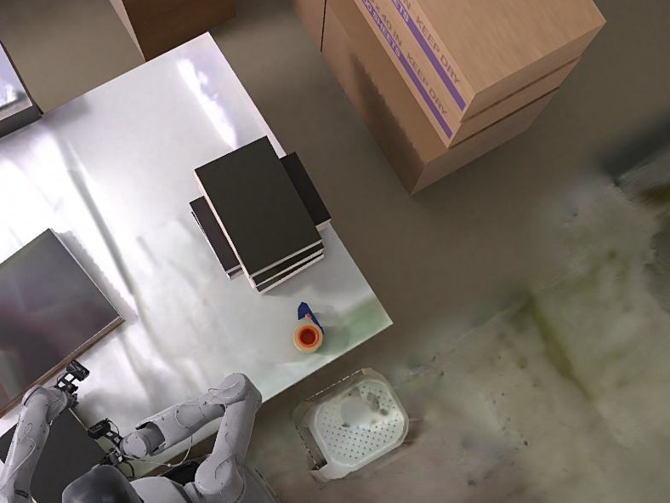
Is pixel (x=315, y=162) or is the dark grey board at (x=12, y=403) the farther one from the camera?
Pixel (x=315, y=162)
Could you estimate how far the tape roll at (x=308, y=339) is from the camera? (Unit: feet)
9.3 ft
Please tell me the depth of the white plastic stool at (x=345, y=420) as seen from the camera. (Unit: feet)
9.9 ft
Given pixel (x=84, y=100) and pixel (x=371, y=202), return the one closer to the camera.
Pixel (x=84, y=100)
